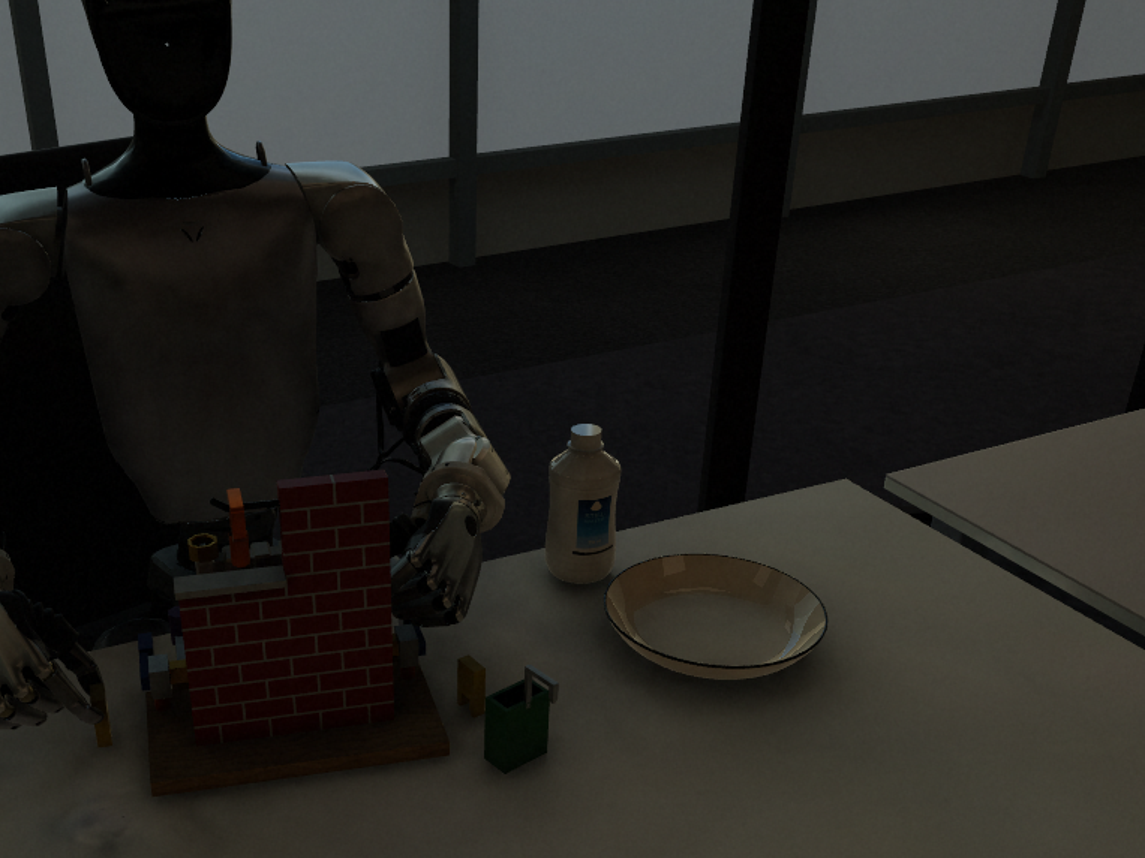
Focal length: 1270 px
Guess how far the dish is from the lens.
Approx. 1.081 metres
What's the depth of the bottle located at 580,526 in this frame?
Approx. 1.135 metres
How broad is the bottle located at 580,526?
Approx. 0.058 metres
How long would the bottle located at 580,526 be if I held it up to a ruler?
Approx. 0.146 metres
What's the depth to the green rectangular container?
Approx. 0.917 metres
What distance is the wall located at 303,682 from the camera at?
Approx. 0.937 metres
